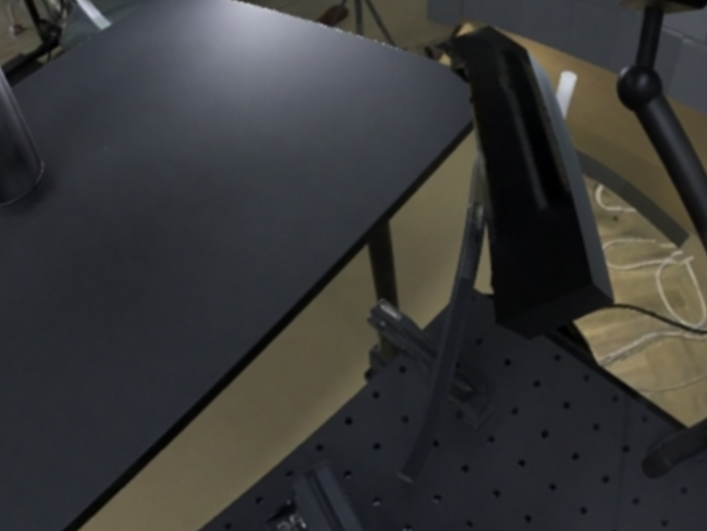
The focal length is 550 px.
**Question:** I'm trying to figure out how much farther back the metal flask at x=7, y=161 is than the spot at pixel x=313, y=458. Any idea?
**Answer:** Around 116 millimetres.

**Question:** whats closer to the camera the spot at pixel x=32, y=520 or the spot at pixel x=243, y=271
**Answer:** The spot at pixel x=32, y=520.

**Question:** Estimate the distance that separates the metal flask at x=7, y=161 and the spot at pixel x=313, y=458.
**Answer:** Around 445 millimetres.

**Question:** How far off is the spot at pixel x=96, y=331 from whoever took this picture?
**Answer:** Around 471 millimetres.

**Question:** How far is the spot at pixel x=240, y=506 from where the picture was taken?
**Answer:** Around 373 millimetres.

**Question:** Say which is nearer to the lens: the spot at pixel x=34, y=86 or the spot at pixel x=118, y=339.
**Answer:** The spot at pixel x=118, y=339.

